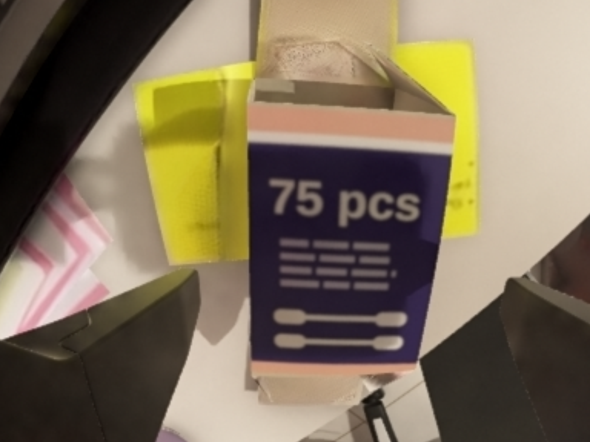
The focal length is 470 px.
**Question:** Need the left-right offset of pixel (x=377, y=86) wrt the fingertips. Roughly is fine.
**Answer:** About 0.01 m right, I think.

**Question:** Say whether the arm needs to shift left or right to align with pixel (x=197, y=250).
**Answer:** Confirmed: left.

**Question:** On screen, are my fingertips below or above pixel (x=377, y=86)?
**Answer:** The fingertips appear below pixel (x=377, y=86) in the photo.

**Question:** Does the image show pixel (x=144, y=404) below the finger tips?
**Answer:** Yes.

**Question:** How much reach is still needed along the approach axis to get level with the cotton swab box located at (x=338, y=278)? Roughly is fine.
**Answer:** Estimated 0.02 m.

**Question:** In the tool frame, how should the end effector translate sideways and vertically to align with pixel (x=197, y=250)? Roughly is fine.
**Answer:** The gripper should go 0.06 m left and 0.02 m down.

